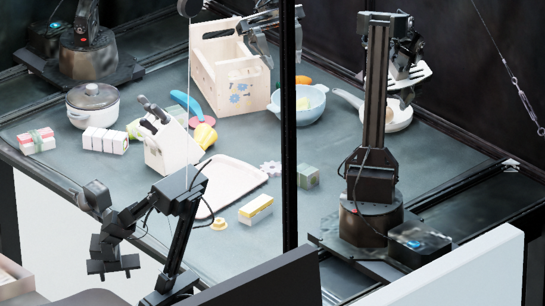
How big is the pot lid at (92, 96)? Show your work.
True size ≈ 11.8 cm
Edge pixels: (65, 96), (120, 96)
Size in the image = 120 - 65 = 55 px
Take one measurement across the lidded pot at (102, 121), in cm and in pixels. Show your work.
True size ≈ 11.6 cm
Edge pixels: (67, 116), (118, 113)
Size in the image = sqrt((118 - 67)^2 + (116 - 113)^2) = 51 px
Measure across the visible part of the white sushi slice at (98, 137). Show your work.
True size ≈ 4.9 cm
Edge pixels: (96, 151), (101, 128)
Size in the image = sqrt((101 - 96)^2 + (151 - 128)^2) = 24 px
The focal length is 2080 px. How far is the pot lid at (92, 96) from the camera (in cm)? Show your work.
Distance from the camera = focal length * true size / size in the image = 2080 * 11.8 / 55 = 446.3 cm
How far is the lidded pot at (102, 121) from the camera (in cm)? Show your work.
Distance from the camera = focal length * true size / size in the image = 2080 * 11.6 / 51 = 473.1 cm
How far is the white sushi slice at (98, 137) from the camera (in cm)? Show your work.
Distance from the camera = focal length * true size / size in the image = 2080 * 4.9 / 24 = 424.7 cm
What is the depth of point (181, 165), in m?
4.352
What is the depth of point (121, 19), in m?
4.917
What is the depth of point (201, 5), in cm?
353.3
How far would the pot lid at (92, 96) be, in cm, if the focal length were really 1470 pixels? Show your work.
Distance from the camera = focal length * true size / size in the image = 1470 * 11.8 / 55 = 315.4 cm
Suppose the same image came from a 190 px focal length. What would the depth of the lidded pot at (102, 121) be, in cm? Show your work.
Distance from the camera = focal length * true size / size in the image = 190 * 11.6 / 51 = 43.2 cm
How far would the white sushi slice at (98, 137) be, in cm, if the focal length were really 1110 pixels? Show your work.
Distance from the camera = focal length * true size / size in the image = 1110 * 4.9 / 24 = 226.6 cm
